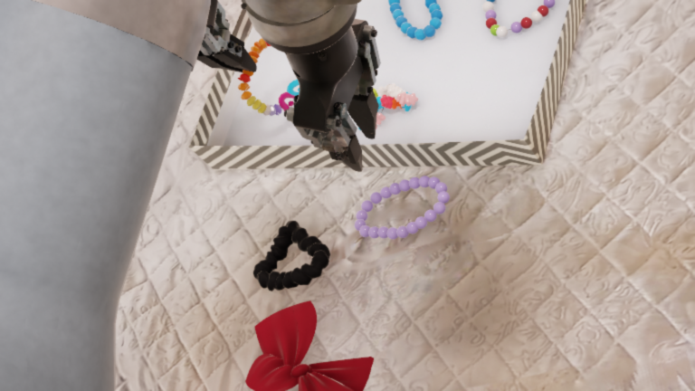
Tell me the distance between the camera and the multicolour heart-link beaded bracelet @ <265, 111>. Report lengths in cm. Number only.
131
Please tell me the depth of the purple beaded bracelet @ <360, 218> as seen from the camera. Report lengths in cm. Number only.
123
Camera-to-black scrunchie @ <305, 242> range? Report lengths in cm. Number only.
124
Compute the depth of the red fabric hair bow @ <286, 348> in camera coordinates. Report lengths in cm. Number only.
117
